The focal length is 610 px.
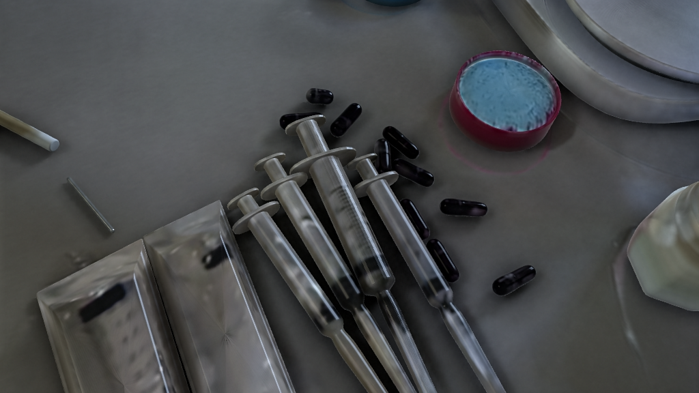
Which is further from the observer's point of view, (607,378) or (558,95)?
(558,95)

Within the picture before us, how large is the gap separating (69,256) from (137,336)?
52 millimetres

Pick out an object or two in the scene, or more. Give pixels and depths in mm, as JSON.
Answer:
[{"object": "capped syringe", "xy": [425, 279], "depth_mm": 242}]

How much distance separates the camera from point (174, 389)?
0.704 ft

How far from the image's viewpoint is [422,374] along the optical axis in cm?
22.3

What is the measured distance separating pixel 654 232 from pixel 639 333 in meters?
0.043

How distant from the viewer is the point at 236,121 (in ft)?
0.935

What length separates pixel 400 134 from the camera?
279mm

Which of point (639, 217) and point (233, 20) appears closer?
point (639, 217)

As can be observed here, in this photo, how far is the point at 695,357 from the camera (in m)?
0.245

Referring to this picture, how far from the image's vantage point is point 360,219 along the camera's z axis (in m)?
0.248

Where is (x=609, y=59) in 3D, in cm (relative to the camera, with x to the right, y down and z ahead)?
(12.4, -6.5, 29.2)

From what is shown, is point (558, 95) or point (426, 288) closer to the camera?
point (426, 288)

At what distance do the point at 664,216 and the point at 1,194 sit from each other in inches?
10.55

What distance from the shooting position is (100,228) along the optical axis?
9.93 inches

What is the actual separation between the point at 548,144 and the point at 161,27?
7.91 inches

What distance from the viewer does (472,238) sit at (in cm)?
26.4

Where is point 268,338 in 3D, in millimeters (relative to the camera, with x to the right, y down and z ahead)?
(-30, 53, 231)
